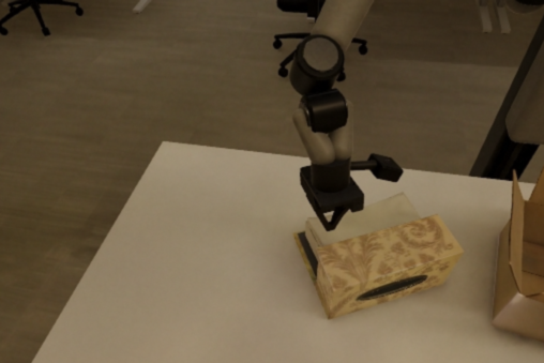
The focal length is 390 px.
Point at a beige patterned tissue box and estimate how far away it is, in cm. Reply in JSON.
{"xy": [346, 285], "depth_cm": 62.0}
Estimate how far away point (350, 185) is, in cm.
57.3
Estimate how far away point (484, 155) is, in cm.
115.5
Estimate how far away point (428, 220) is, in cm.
69.1
